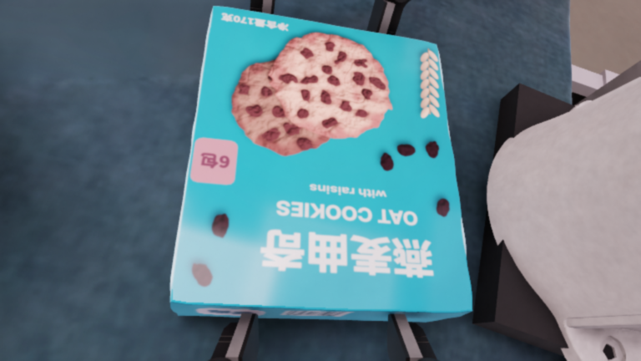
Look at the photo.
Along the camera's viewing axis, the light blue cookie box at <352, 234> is 18.7 centimeters out.
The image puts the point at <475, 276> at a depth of 25.7 centimeters.
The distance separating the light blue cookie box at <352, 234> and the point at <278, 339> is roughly 7.7 centimeters.
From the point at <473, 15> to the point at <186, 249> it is 30.6 centimeters.
